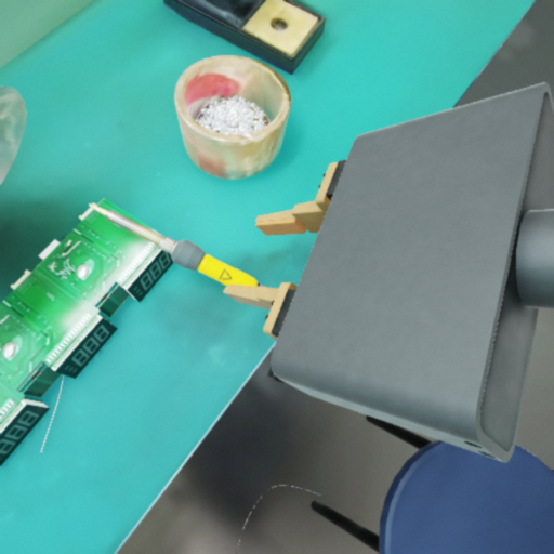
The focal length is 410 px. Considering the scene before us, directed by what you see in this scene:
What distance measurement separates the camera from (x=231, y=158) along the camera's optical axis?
0.326 meters

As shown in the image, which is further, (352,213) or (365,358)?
(352,213)

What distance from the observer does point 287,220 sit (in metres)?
0.247

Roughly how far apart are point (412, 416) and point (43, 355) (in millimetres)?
246

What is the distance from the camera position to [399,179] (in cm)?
18.1

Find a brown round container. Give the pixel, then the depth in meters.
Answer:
[208, 80], 0.347 meters

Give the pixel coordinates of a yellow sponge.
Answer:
(292, 16)

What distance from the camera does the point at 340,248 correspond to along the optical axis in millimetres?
183

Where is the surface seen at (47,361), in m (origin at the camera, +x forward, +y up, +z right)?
(0.271, -0.057, -0.154)

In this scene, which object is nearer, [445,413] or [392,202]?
[445,413]

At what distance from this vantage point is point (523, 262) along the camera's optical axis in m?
0.138

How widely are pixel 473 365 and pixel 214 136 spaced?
250mm

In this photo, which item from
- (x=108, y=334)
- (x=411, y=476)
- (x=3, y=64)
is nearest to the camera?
(x=108, y=334)

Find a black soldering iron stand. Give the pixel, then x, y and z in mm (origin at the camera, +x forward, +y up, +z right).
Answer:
(205,12), at (395, 258, -70)

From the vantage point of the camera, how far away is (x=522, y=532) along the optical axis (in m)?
0.556

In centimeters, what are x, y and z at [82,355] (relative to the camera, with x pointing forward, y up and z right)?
(28.7, -5.6, -13.7)

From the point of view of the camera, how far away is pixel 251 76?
34.8cm

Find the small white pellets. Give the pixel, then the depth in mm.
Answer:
[240,121], 344 mm

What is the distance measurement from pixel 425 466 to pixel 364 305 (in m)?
0.518

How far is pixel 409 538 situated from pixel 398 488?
2.37 inches

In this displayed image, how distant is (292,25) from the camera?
1.312 feet
